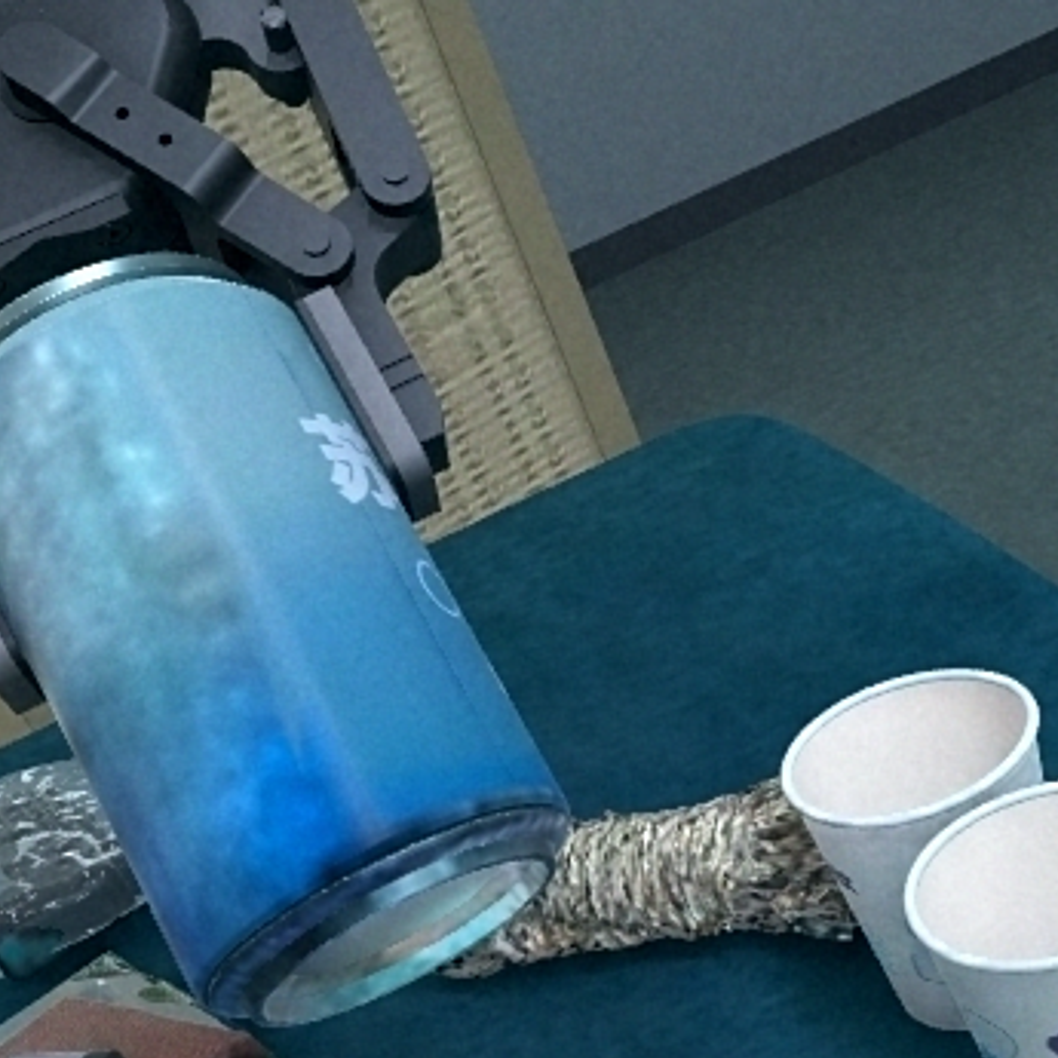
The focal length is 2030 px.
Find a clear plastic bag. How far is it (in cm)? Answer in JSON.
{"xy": [1, 844], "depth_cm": 81.9}
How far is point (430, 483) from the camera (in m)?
0.34
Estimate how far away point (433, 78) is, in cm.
141.1
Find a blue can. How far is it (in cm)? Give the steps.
Position in the image: (341, 719)
Endpoints: (67, 273), (419, 977)
Apparent size = √((419 - 67)² + (977 - 273)²) = 787 px
Actual size ≈ 12.6 cm
Depth = focal length · actual size / apparent size = 2030 · 12.6 / 787 = 32.5 cm
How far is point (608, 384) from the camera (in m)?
1.54
